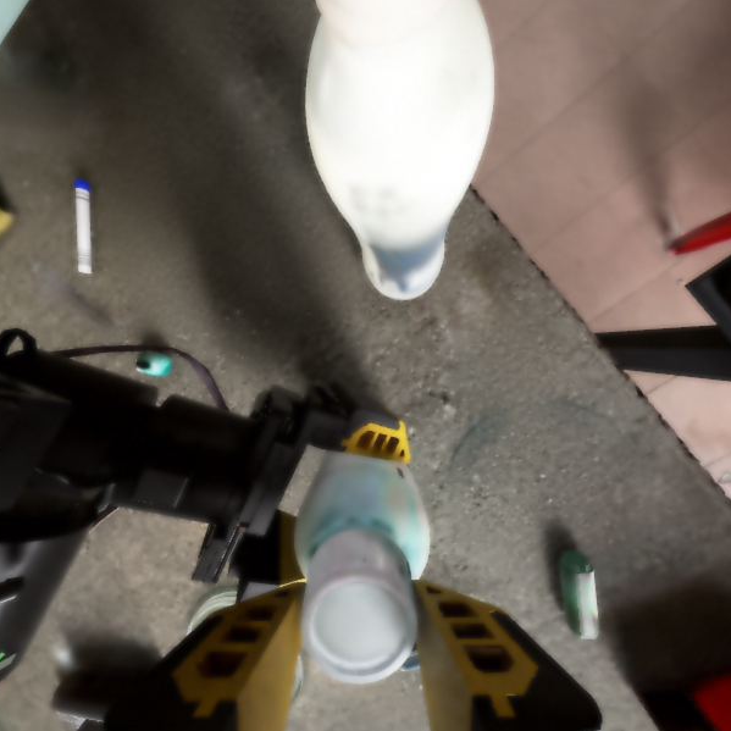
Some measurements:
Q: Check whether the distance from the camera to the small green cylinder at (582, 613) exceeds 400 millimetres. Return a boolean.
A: False
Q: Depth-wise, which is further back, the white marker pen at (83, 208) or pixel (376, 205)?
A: The white marker pen at (83, 208)
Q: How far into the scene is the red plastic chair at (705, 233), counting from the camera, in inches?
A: 30.1 inches
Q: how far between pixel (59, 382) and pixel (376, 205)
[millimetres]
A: 146 millimetres
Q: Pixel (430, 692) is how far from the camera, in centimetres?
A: 8.5 centimetres
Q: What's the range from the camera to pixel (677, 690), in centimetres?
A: 24.6 centimetres
